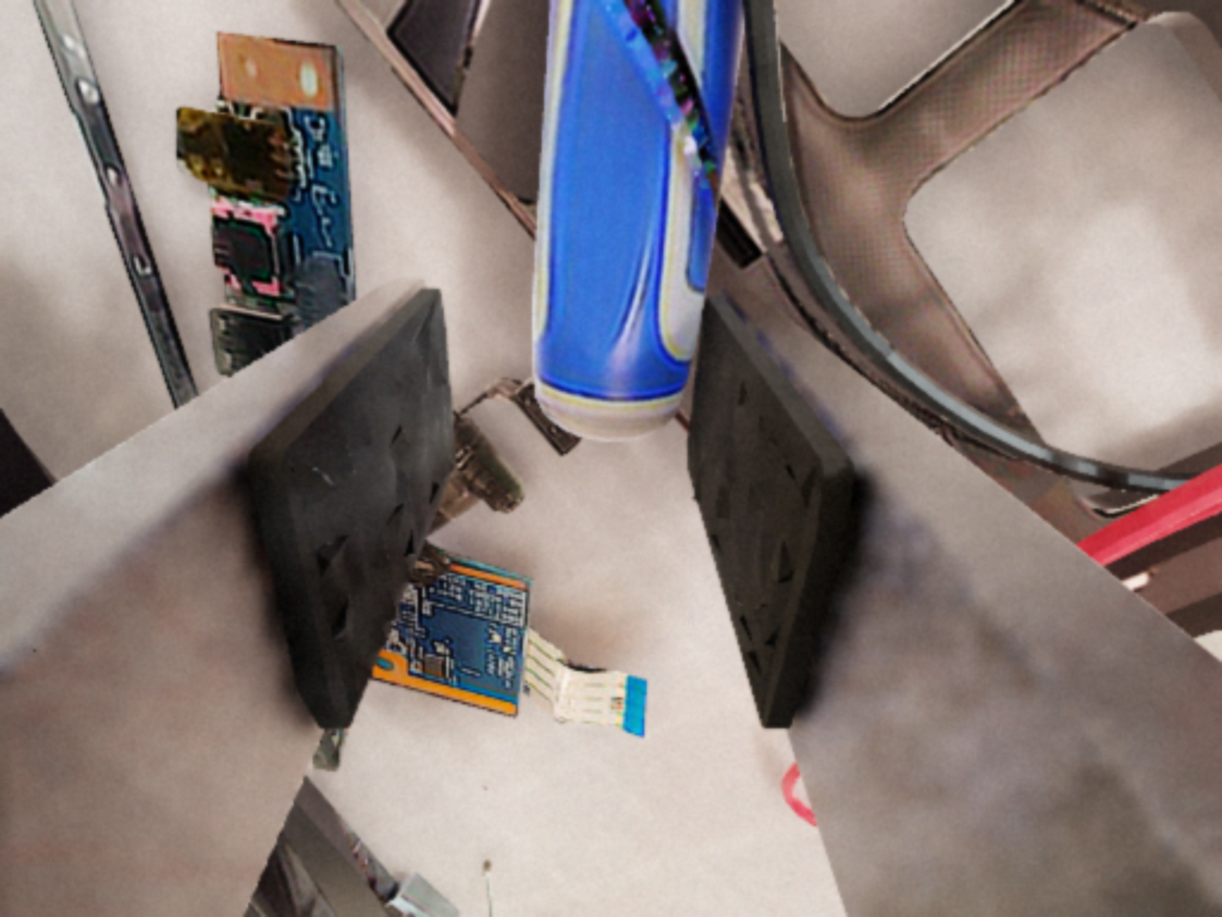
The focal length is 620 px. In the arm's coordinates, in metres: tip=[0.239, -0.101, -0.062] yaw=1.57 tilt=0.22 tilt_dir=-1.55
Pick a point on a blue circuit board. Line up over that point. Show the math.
Blue circuit board: pixel (273, 280)
Where the gripper would land: (595, 350)
Error right in the image ≈ -0.053 m
Error up in the image ≈ 0.006 m
Image right, in the arm's axes = (cos(yaw), sin(yaw)) = (cos(1.57), sin(1.57)) = (0.001, 1.000)
Image up, in the arm's axes = (-sin(yaw), cos(yaw)) = (-1.000, 0.001)
Move = error right × image right + error up × image up = -0.053 × (0.001, 1.000) + 0.006 × (-1.000, 0.001) = (-0.006, -0.053) m
Goal = tip + move = (0.239, -0.101) + (-0.006, -0.053) = (0.233, -0.154) m
Distance to move = √((-0.006)² + (-0.053)²) = 0.053 m
Lined up before moving (within 0.02 m)? 0.053 ≥ 0.02, so no
